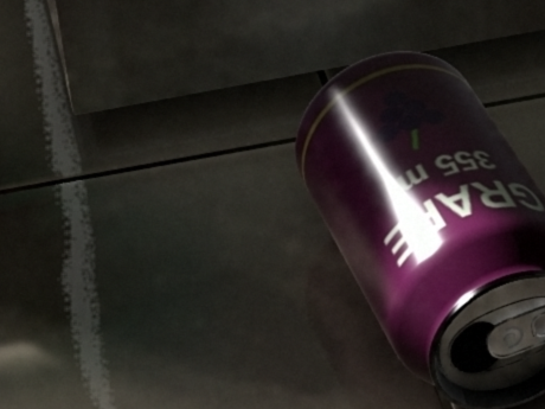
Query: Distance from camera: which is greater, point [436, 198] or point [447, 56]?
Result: point [447, 56]
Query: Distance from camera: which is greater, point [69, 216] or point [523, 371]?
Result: point [69, 216]
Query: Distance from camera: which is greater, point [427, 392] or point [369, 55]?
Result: point [369, 55]
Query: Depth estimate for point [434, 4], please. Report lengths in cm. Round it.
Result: approximately 78 cm
